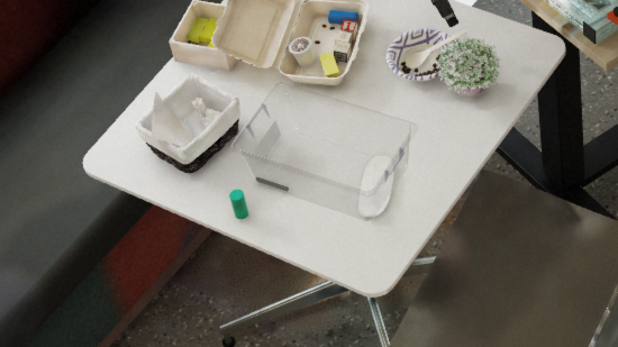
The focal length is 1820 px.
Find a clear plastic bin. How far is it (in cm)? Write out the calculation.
Position in the image: (276, 143)
Edges: (245, 126), (402, 175)
Span in pixels = sqrt((402 - 245)^2 + (175 - 126)^2) = 164 px
Actual span ≈ 33.0 cm
Depth = focal length * actual span / span in pixels = 1820 * 33.0 / 164 = 366.2 cm
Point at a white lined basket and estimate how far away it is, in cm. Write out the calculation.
Position in the image: (209, 96)
Edges: (167, 94), (219, 150)
Span in pixels = sqrt((219 - 167)^2 + (150 - 94)^2) = 76 px
Actual span ≈ 16.0 cm
Depth = focal length * actual span / span in pixels = 1820 * 16.0 / 76 = 383.2 cm
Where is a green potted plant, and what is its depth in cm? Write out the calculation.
Position in the image: (456, 61)
Edges: (446, 82), (494, 47)
Span in pixels = sqrt((494 - 446)^2 + (82 - 47)^2) = 59 px
Actual span ≈ 12.2 cm
Depth = focal length * actual span / span in pixels = 1820 * 12.2 / 59 = 376.3 cm
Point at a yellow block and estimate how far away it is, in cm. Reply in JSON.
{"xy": [330, 69], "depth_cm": 382.2}
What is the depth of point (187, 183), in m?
3.72
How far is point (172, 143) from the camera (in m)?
3.68
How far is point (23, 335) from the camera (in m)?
3.94
